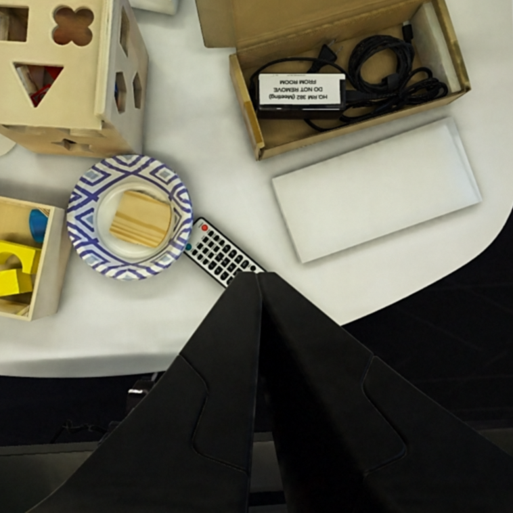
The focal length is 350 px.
The power adapter at column 304, row 91 lies roughly 0.410 m from the fingertips.
The lateral shift required before the jaws line up with the white slab at column 397, row 183 is 0.211 m to the right.
Counting only the direction the gripper points, the wooden block at column 136, row 213 is ahead of the jaw tips by 0.350 m.
The spot at pixel column 231, row 19 has a depth from the camera of 0.392 m.
Compared with the fingertips, the wooden block at column 136, row 213 sits off to the side by 0.119 m to the left.
In the pointing direction, the distance still to close between the jaws and the white slab at column 397, row 183 is 0.365 m.
The spot at pixel column 130, row 340 lies roughly 0.408 m from the fingertips.
